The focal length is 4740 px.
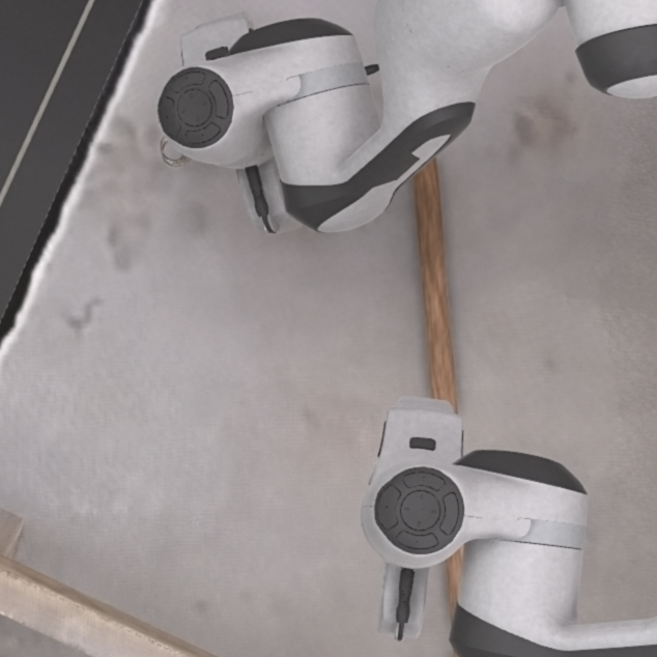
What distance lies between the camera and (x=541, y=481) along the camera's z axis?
376.7 cm

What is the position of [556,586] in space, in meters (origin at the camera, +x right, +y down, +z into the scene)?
(0.181, 0.205, 3.766)

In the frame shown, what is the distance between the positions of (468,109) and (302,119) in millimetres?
189

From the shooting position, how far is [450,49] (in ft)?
12.500

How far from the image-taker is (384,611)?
3.902m

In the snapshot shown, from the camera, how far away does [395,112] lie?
3904mm

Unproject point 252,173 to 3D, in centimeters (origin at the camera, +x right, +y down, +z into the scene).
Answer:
(-6.7, -13.6, 417.1)

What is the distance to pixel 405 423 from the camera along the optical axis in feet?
12.741

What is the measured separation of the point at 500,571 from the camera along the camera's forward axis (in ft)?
12.340

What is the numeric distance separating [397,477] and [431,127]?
32.4 cm

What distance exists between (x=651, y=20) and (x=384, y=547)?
467mm

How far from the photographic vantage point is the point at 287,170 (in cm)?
404.7

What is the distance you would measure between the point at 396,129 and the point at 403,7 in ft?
0.425

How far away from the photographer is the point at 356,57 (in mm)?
4059

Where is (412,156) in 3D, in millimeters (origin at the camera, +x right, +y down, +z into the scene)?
(70, -143, 3945)

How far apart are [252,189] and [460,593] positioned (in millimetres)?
534

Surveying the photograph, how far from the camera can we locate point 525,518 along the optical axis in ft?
12.324
